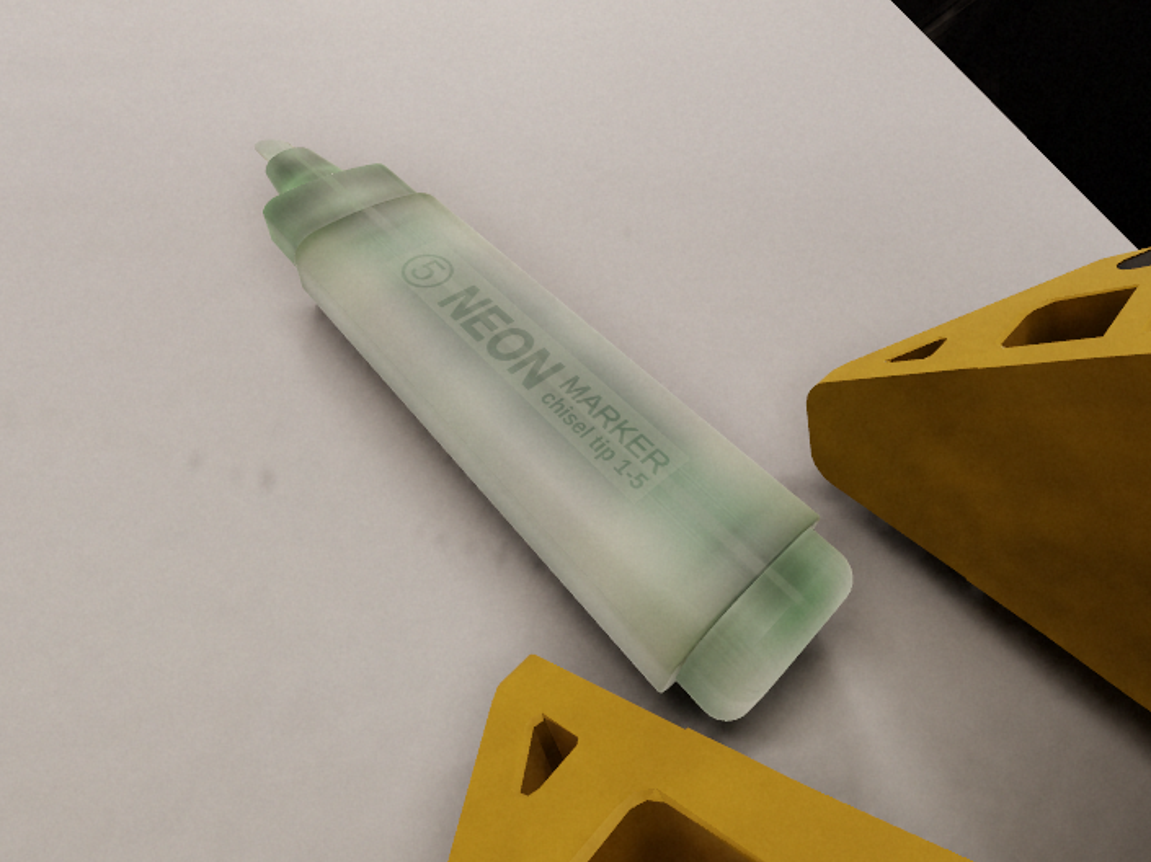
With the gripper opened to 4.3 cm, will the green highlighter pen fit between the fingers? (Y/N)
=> Y
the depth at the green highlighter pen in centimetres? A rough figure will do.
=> About 7 cm
